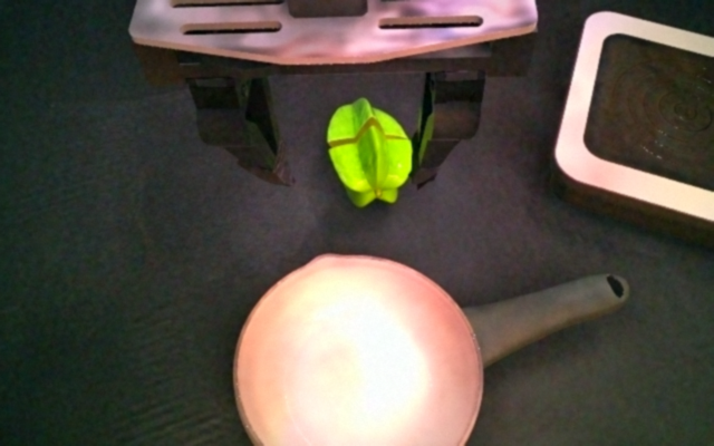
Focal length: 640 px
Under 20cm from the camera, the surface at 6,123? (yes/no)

no

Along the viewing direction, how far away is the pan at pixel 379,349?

33.8cm

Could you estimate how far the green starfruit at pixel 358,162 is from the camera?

36.5cm

